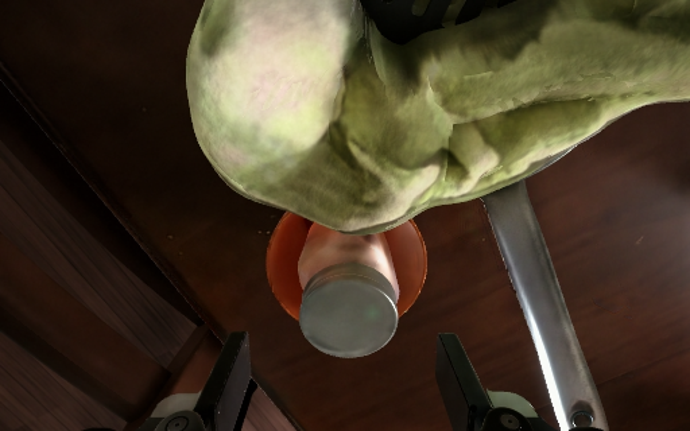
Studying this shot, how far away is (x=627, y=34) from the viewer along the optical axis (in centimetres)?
12.6

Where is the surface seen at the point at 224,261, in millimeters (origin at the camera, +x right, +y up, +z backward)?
(-86, -33, -274)

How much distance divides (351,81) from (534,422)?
121 millimetres

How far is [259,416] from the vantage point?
4.280 ft

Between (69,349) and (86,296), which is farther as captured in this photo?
(86,296)

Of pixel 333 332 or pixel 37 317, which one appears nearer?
pixel 333 332

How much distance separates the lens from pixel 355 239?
0.176 meters

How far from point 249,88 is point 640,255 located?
293 mm

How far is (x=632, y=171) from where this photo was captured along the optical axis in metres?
0.252

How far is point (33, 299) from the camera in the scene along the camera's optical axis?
0.247 m

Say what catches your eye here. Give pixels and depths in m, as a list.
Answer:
- steel pot (555,329): 0.193 m

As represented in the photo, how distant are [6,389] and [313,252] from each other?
5.413ft

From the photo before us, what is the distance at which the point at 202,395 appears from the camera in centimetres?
11.1

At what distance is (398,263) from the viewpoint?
219 millimetres

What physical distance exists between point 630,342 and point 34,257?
4.536 feet

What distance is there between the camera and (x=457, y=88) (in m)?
0.140

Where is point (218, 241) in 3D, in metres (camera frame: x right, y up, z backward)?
(-0.089, -0.018, -0.268)

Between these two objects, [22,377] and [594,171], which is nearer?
[594,171]
